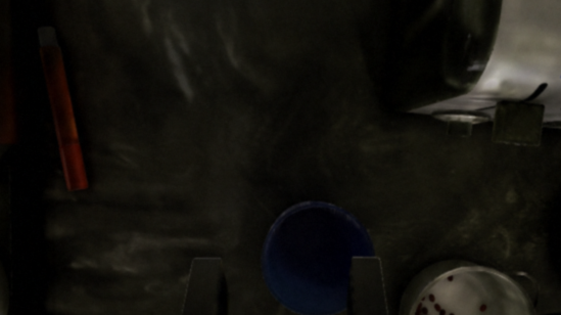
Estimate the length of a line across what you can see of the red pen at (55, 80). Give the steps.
True span ≈ 11.0 cm
Endpoints: (45, 26), (69, 145)
Apparent span = √((69 - 45)² + (145 - 26)²) = 121 px
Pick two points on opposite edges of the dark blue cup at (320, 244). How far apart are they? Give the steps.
True span ≈ 8.9 cm
Endpoints: (287, 308), (340, 207)
Apparent span = √((340 - 287)² + (308 - 207)²) = 114 px
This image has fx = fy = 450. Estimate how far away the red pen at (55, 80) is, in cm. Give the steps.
Depth = focal length · true span / apparent span = 450 · 11.0 / 121 = 40.9 cm
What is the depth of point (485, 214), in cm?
46.2
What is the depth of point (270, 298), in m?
0.458
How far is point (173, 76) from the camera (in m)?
0.437
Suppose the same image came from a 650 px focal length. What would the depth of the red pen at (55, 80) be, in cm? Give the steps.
Depth = focal length · true span / apparent span = 650 · 11.0 / 121 = 59.1 cm
